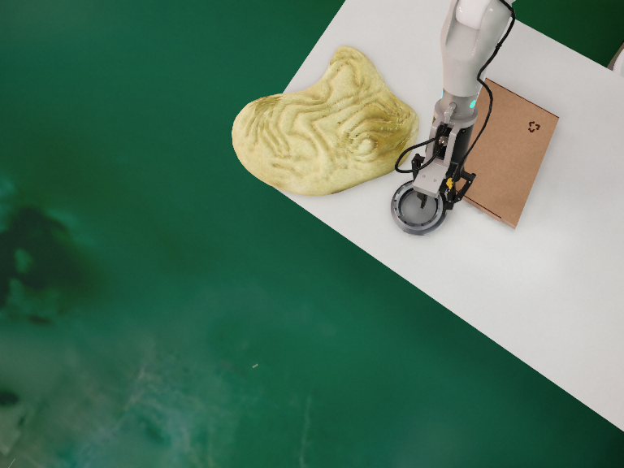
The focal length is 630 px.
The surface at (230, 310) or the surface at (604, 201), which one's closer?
the surface at (604, 201)
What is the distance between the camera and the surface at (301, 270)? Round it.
approx. 2.1 meters
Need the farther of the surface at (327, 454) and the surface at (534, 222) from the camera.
the surface at (327, 454)
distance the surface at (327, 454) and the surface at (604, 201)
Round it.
approx. 1.2 meters
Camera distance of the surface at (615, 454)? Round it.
approx. 1.8 meters
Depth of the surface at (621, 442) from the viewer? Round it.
approx. 1.8 meters
